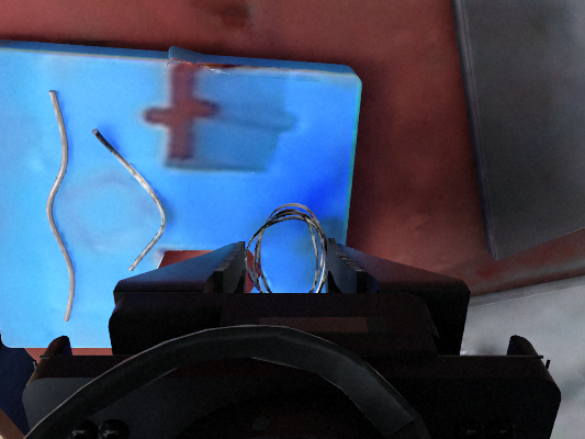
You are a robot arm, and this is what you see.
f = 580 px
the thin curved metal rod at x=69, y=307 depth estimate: 24.0 centimetres
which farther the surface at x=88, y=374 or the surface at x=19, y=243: the surface at x=19, y=243
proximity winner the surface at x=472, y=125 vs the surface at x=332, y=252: the surface at x=332, y=252
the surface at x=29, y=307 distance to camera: 23.9 centimetres
